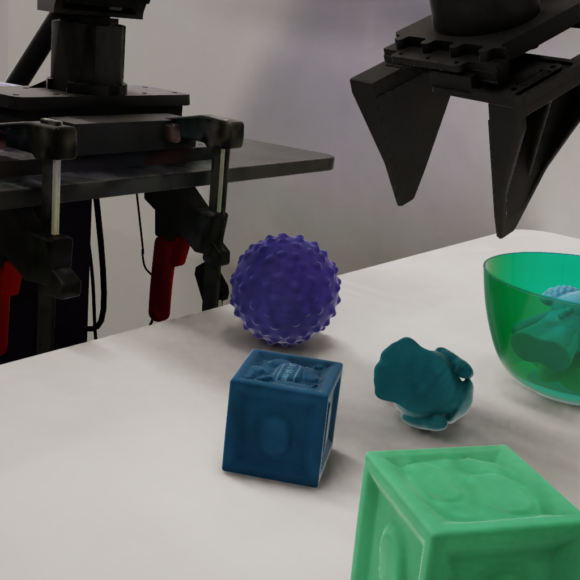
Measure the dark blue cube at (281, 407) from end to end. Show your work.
Actual size ≈ 7.4 cm
Edges: (270, 479), (291, 354)
Size in the image = √((291 - 270)² + (479 - 354)²) = 127 px
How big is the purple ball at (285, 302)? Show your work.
Actual size ≈ 8.5 cm
Edges: (285, 234), (285, 346)
Size in the image = 346 - 234 = 112 px
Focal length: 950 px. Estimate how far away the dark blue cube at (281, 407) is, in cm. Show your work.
Depth = focal length × actual size / size in the image = 950 × 7.4 / 127 = 55.4 cm
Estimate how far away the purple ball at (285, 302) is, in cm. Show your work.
Depth = focal length × actual size / size in the image = 950 × 8.5 / 112 = 72.1 cm
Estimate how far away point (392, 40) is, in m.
1.346
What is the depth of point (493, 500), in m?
0.293
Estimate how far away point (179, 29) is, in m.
1.599
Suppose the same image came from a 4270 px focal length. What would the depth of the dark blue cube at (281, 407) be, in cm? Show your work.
Depth = focal length × actual size / size in the image = 4270 × 7.4 / 127 = 248.8 cm
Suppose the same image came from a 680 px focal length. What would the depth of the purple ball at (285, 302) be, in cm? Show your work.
Depth = focal length × actual size / size in the image = 680 × 8.5 / 112 = 51.6 cm
